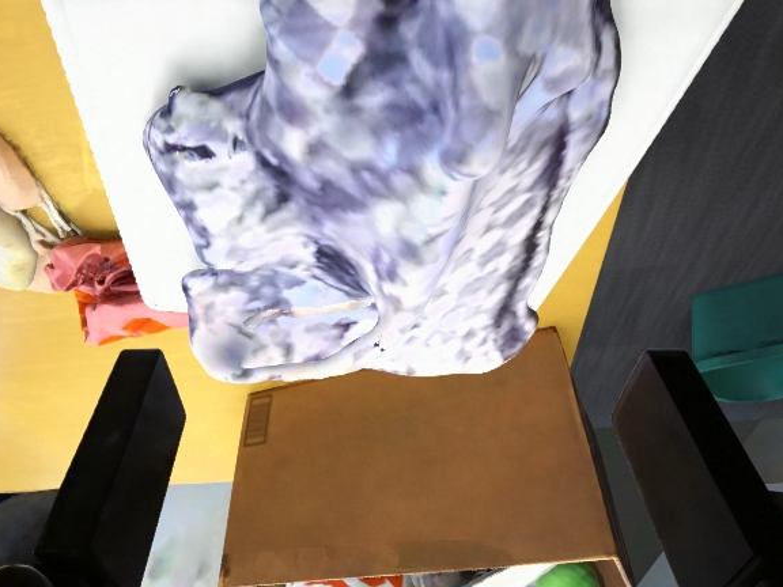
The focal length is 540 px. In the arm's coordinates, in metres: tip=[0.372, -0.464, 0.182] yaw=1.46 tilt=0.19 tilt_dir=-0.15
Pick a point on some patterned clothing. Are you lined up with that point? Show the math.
Patterned clothing: at (306, 215)
Where the gripper would land: (388, 82)
Gap right in the picture ≈ -0.032 m
Gap up in the picture ≈ -0.074 m
Picture right, in the arm's axes = (cos(yaw), sin(yaw)) = (cos(1.46), sin(1.46)) = (0.111, 0.994)
Picture up, in the arm's axes = (-sin(yaw), cos(yaw)) = (-0.994, 0.111)
Move = gap right × picture right + gap up × picture up = -0.032 × (0.111, 0.994) + (-0.074) × (-0.994, 0.111) = (0.070, -0.040) m
Goal = tip + move = (0.372, -0.464) + (0.070, -0.040) = (0.442, -0.504) m
Length of the move = √(0.070² + (-0.040)²) = 0.081 m
Lined up (within 0.02 m)? 0.081 ≥ 0.02, so no
